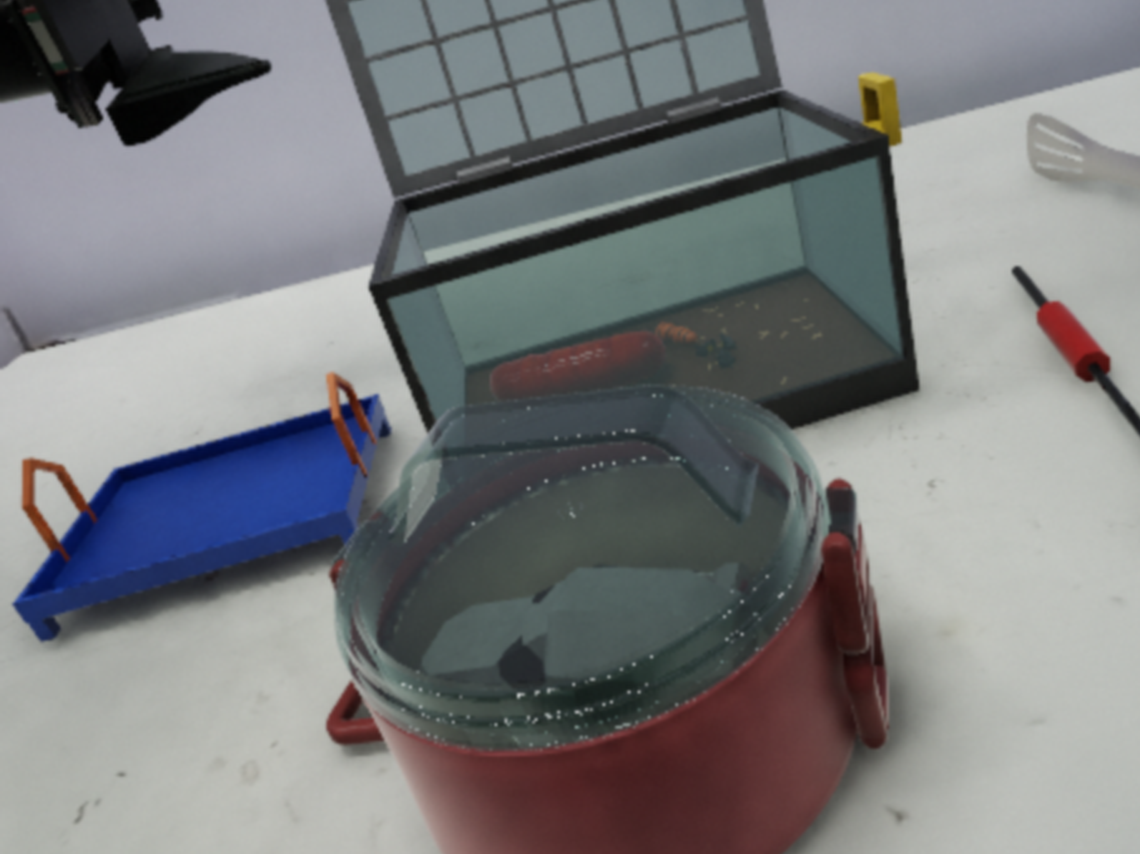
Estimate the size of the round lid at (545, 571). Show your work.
Real span: about 14.5 cm
Endpoints: (334, 595), (855, 537)
Apparent span = sqrt((855 - 334)^2 + (595 - 537)^2) = 524 px
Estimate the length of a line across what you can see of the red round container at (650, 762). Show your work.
Real span: about 13.0 cm
Endpoints: (424, 819), (888, 703)
Apparent span = sqrt((888 - 424)^2 + (819 - 703)^2) = 478 px
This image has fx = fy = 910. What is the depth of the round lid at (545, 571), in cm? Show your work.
Distance from the camera = focal length * real span / apparent span = 910 * 14.5 / 524 = 25.2 cm
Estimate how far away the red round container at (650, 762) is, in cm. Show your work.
Distance from the camera = focal length * real span / apparent span = 910 * 13.0 / 478 = 24.7 cm
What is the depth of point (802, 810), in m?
0.245
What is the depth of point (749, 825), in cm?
23.4
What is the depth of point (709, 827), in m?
0.228
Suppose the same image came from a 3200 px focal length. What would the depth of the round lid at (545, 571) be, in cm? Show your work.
Distance from the camera = focal length * real span / apparent span = 3200 * 14.5 / 524 = 88.5 cm
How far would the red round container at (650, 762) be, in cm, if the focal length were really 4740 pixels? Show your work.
Distance from the camera = focal length * real span / apparent span = 4740 * 13.0 / 478 = 128.9 cm
